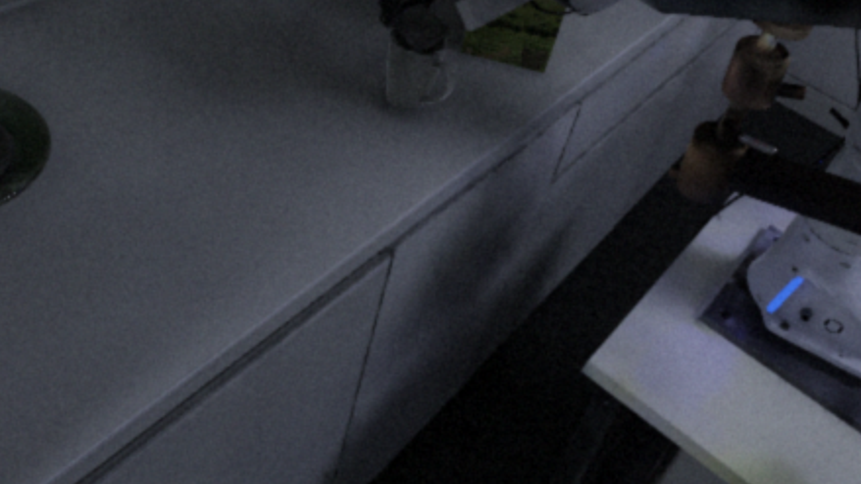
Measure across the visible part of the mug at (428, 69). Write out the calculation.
True span: about 8.9 cm
Edges: (386, 69), (454, 69)
Span in the image = 454 - 386 = 68 px
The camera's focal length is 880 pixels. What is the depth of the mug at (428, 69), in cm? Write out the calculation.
Distance from the camera = focal length * true span / span in the image = 880 * 8.9 / 68 = 115.2 cm
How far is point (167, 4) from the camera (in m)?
1.212
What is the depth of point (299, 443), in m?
1.139
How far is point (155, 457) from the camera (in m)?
0.824
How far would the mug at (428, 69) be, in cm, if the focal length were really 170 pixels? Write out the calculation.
Distance from the camera = focal length * true span / span in the image = 170 * 8.9 / 68 = 22.2 cm
